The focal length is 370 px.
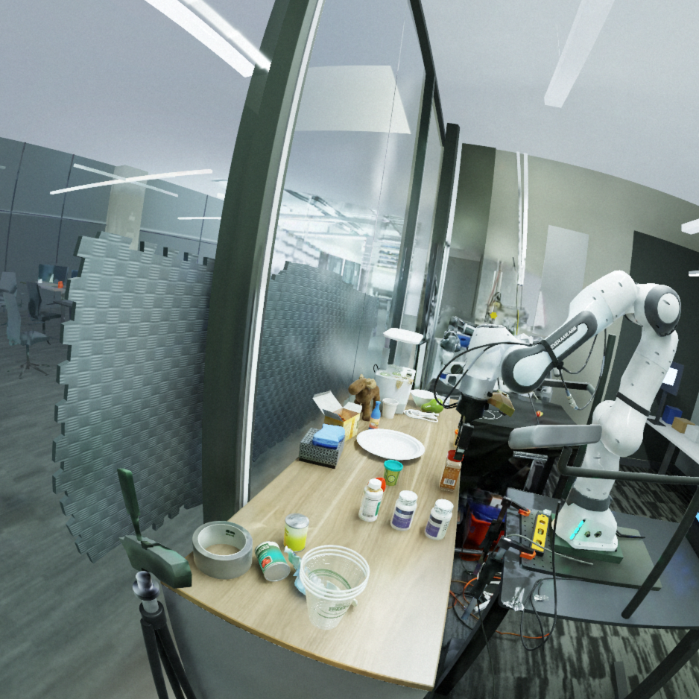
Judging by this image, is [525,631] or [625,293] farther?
[525,631]

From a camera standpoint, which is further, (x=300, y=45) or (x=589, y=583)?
(x=589, y=583)

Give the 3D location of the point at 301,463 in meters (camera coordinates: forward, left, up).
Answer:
(0.961, 0.130, -0.310)

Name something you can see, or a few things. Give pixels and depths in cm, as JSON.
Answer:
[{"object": "patterned box", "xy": [331, 457], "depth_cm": 95.0}, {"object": "white plate", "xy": [375, 446], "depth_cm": 113.8}, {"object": "yellow open box", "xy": [328, 406], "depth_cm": 116.7}, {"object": "tripod", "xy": [159, 560], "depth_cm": 41.3}, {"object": "white appliance", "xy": [392, 375], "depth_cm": 148.1}, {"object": "clear plastic cup", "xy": [336, 577], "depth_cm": 48.3}]

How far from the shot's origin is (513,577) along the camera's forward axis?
0.718 m

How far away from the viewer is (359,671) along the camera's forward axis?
0.375m

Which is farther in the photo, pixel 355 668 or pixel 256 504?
pixel 256 504

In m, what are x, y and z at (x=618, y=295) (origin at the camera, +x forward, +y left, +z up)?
(0.686, -0.624, 0.121)

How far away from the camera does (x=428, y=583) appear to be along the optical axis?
568 mm

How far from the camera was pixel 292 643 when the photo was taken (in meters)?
0.407

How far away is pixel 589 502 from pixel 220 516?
0.931 m

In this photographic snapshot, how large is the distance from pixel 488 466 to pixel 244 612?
1635 mm

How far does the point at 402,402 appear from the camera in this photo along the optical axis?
1441 mm

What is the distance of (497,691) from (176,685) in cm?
139.3

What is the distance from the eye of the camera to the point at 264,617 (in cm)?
44.7

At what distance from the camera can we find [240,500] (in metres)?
0.745

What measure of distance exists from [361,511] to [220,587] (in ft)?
1.161

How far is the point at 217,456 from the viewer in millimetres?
715
